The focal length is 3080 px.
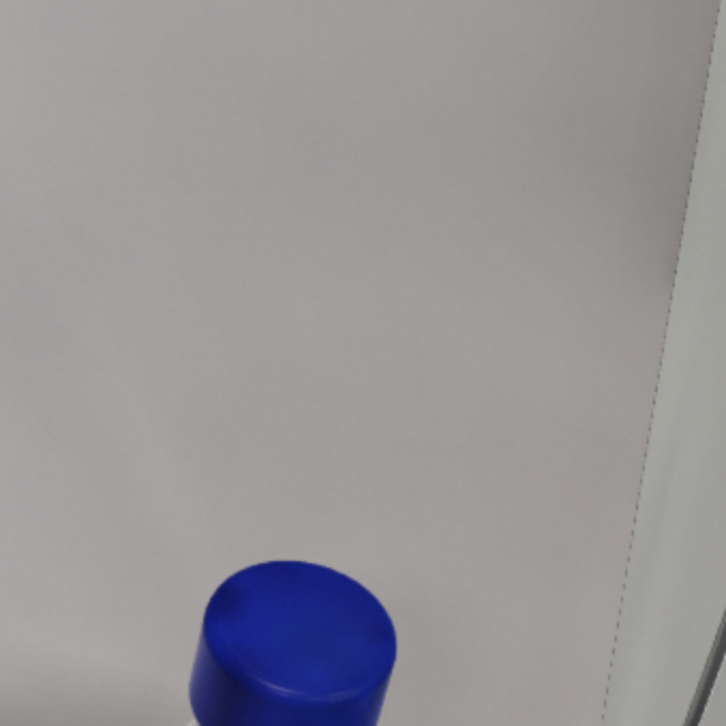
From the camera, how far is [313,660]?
18.32 inches

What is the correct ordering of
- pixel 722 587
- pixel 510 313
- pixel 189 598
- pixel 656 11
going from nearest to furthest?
1. pixel 722 587
2. pixel 189 598
3. pixel 510 313
4. pixel 656 11

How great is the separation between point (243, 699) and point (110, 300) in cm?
44.2

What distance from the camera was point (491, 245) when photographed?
0.950 metres

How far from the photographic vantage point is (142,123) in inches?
37.92

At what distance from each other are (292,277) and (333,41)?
12.5cm

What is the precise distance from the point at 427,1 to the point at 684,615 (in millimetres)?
429

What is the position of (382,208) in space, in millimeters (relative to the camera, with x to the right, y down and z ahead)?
(6, -48, 953)

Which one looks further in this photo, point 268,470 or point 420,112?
point 420,112

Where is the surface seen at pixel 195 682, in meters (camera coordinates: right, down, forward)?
(-0.026, 0.049, 0.473)

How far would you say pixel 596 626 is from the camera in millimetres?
833

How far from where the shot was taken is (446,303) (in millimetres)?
925

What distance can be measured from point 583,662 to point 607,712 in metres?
0.037

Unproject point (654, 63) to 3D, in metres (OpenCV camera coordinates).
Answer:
(0.098, -0.101, 1.041)

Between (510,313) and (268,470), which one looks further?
(510,313)

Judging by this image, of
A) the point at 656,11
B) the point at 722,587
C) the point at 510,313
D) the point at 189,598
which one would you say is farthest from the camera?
the point at 656,11

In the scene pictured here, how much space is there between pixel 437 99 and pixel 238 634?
21.74 inches

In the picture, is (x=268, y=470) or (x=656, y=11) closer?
(x=268, y=470)

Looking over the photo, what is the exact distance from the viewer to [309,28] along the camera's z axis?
1019 millimetres

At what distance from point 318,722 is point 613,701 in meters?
0.321

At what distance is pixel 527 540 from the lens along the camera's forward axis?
853 mm

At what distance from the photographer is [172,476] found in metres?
0.846

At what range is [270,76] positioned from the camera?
995 mm
